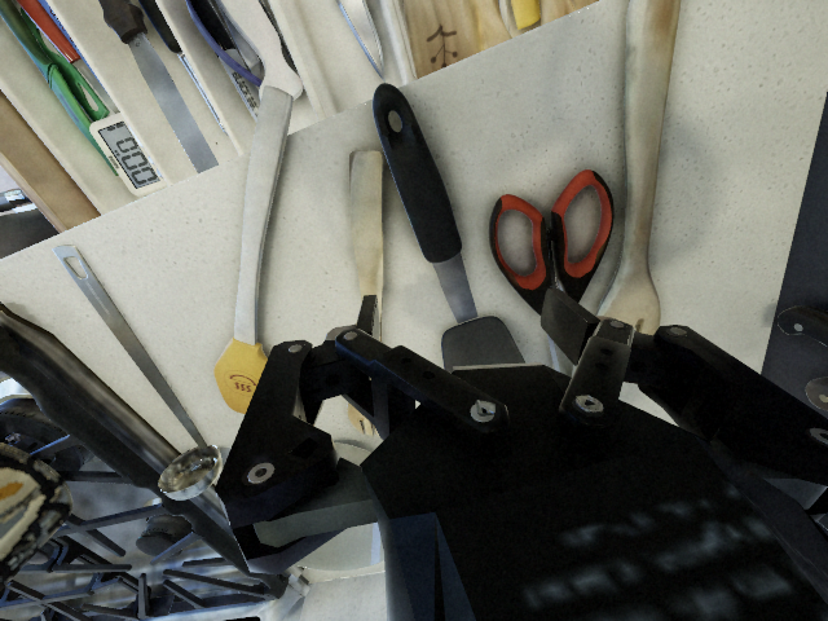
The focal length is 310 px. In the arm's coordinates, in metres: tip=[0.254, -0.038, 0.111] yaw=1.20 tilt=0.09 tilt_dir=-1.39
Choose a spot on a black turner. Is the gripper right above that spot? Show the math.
Black turner: pixel (436, 245)
Where the gripper would land: (445, 250)
Gap right in the picture ≈ -0.007 m
Gap up in the picture ≈ 0.004 m
Picture right, in the arm's axes = (cos(yaw), sin(yaw)) = (cos(1.20), sin(1.20)) = (0.362, 0.932)
Picture up, in the arm's axes = (-sin(yaw), cos(yaw)) = (-0.932, 0.362)
Move = gap right · picture right + gap up · picture up = -0.007 · (0.362, 0.932) + 0.004 · (-0.932, 0.362) = (-0.006, -0.005) m
Target = tip + move = (0.254, -0.038) + (-0.006, -0.005) = (0.248, -0.043) m
Length of the move = √((-0.006)² + (-0.005)²) = 0.008 m
Lined up (within 0.02 m)? 0.008 < 0.02, so yes
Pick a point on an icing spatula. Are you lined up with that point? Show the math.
Icing spatula: pixel (130, 16)
Where the gripper would land: (445, 250)
Gap right in the picture ≈ -0.283 m
Gap up in the picture ≈ 0.178 m
Picture right, in the arm's axes = (cos(yaw), sin(yaw)) = (cos(1.20), sin(1.20)) = (0.362, 0.932)
Picture up, in the arm's axes = (-sin(yaw), cos(yaw)) = (-0.932, 0.362)
Move = gap right · picture right + gap up · picture up = -0.283 · (0.362, 0.932) + 0.178 · (-0.932, 0.362) = (-0.268, -0.199) m
Target = tip + move = (0.254, -0.038) + (-0.268, -0.199) = (-0.014, -0.237) m
Length of the move = √((-0.268)² + (-0.199)²) = 0.334 m
Lined up (within 0.02 m)? 0.334 ≥ 0.02, so no
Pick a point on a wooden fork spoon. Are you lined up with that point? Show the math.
Wooden fork spoon: pixel (360, 175)
Where the gripper would land: (445, 250)
Gap right in the picture ≈ -0.063 m
Gap up in the picture ≈ 0.055 m
Picture right, in the arm's axes = (cos(yaw), sin(yaw)) = (cos(1.20), sin(1.20)) = (0.362, 0.932)
Picture up, in the arm's axes = (-sin(yaw), cos(yaw)) = (-0.932, 0.362)
Move = gap right · picture right + gap up · picture up = -0.063 · (0.362, 0.932) + 0.055 · (-0.932, 0.362) = (-0.074, -0.039) m
Target = tip + move = (0.254, -0.038) + (-0.074, -0.039) = (0.180, -0.077) m
Length of the move = √((-0.074)² + (-0.039)²) = 0.084 m
Lined up (within 0.02 m)? 0.084 ≥ 0.02, so no
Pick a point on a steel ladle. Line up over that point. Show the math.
Steel ladle: pixel (196, 465)
Where the gripper would land: (445, 250)
Gap right in the picture ≈ -0.296 m
Gap up in the picture ≈ -0.271 m
Picture right, in the arm's axes = (cos(yaw), sin(yaw)) = (cos(1.20), sin(1.20)) = (0.362, 0.932)
Picture up, in the arm's axes = (-sin(yaw), cos(yaw)) = (-0.932, 0.362)
Move = gap right · picture right + gap up · picture up = -0.296 · (0.362, 0.932) + (-0.271) · (-0.932, 0.362) = (0.145, -0.374) m
Target = tip + move = (0.254, -0.038) + (0.145, -0.374) = (0.399, -0.412) m
Length of the move = √(0.145² + (-0.374)²) = 0.401 m
Lined up to begin with (within 0.02 m)? 0.401 ≥ 0.02, so no
